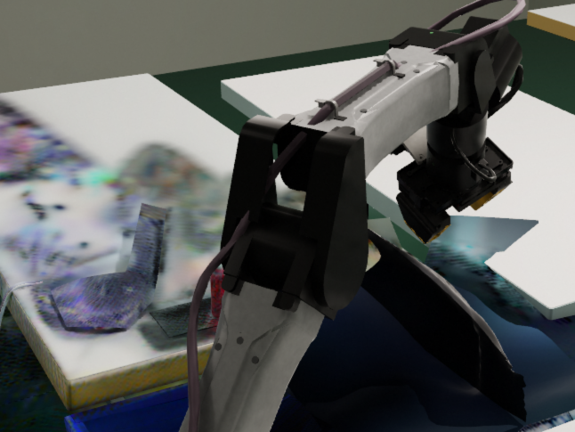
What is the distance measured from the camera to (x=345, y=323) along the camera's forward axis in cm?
119.7

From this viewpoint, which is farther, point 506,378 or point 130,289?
point 130,289

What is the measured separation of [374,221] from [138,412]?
464 millimetres

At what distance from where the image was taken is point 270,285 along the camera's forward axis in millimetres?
738

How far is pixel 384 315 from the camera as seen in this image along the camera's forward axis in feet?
4.00

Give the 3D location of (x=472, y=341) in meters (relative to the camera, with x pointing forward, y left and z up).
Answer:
(1.125, -0.206, -0.140)

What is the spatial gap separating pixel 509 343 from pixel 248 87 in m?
1.05

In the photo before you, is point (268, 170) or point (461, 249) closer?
point (268, 170)

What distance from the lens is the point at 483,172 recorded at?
972mm

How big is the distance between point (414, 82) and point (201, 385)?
11.40 inches

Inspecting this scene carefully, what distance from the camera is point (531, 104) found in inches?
79.40

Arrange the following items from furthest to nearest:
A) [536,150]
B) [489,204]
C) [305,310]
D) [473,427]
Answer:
[536,150] > [489,204] > [473,427] > [305,310]

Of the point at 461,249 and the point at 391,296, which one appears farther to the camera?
the point at 461,249

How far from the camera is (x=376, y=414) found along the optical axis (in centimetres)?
106.0

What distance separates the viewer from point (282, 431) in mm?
1117

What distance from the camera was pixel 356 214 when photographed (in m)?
0.72

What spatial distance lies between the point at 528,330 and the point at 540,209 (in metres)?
0.34

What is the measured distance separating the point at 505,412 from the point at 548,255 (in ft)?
1.33

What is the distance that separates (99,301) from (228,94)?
924 mm

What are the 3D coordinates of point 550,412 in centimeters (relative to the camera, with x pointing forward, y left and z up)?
(108.0, -28.2, -21.1)

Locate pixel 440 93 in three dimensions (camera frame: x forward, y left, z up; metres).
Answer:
(0.828, -0.126, 0.101)

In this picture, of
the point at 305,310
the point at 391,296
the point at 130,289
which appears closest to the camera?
the point at 305,310

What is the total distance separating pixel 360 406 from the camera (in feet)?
3.52
